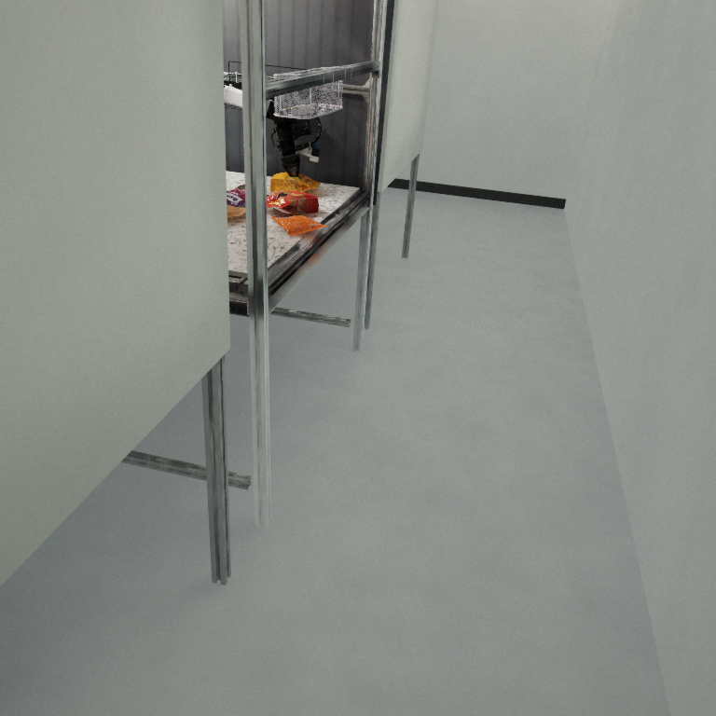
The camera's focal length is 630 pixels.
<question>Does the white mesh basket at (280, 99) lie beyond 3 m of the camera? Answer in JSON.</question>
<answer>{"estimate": false}</answer>
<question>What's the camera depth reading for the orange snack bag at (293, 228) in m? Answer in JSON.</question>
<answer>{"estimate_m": 1.95}</answer>
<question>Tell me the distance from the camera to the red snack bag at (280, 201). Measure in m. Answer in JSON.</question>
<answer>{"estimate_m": 2.14}</answer>
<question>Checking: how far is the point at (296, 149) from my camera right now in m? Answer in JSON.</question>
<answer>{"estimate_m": 2.35}</answer>
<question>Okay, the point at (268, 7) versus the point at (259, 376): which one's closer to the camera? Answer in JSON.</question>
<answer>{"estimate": "point at (259, 376)"}</answer>
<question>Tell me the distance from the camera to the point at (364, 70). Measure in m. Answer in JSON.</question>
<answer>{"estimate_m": 2.20}</answer>
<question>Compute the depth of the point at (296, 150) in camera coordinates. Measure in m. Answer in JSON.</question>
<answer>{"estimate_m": 2.39}</answer>
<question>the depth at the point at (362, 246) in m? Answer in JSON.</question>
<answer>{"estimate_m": 2.72}</answer>
